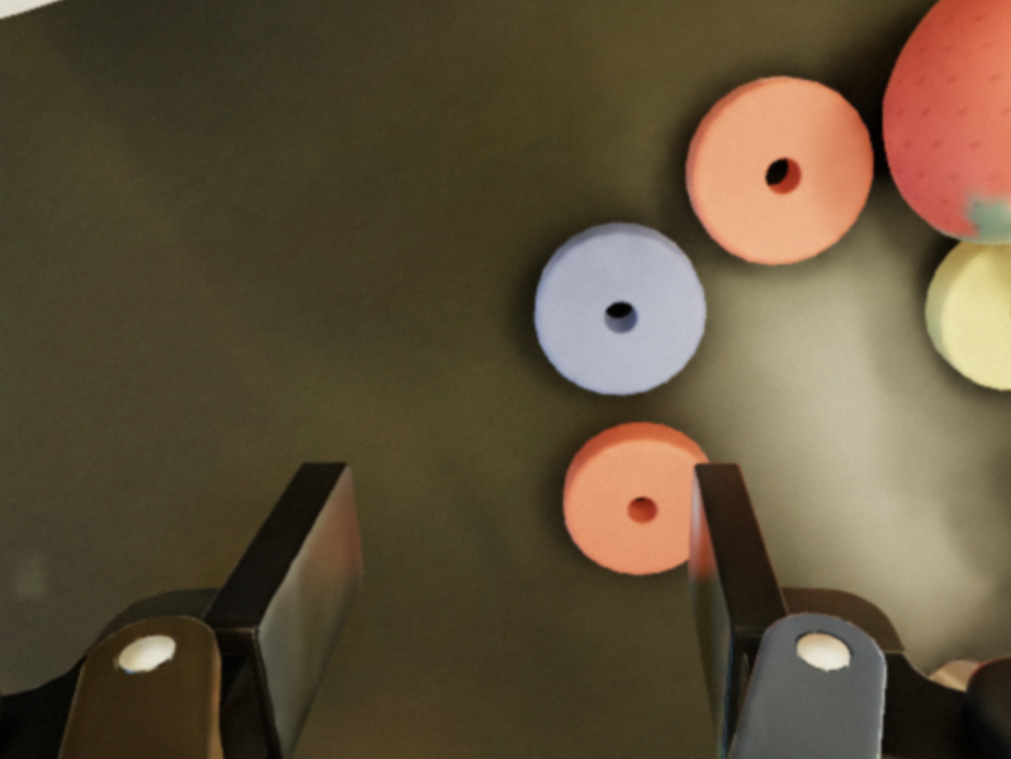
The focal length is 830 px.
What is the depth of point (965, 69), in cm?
13.8
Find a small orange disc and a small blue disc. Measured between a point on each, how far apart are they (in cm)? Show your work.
Small orange disc: pixel (591, 479), depth ~ 19.3 cm
Small blue disc: pixel (578, 283), depth ~ 17.6 cm
Gap in the image plane ~ 4.3 cm
Depth gap = 19.3 - 17.6 = 1.7 cm
Distance = sqrt(gap in the image plane**2 + depth gap**2) = sqrt(4.3**2 + 1.7**2) = 4.6 cm
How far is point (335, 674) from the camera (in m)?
0.23
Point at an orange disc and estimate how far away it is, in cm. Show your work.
Position in the image: (768, 231)
Opposite edges: (685, 170), (873, 170)
Apparent span = 873 - 685 = 188 px
True span ~ 3.8 cm
Distance from the camera = focal length * true span / apparent span = 830 * 3.8 / 188 = 16.8 cm
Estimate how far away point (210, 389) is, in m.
0.20
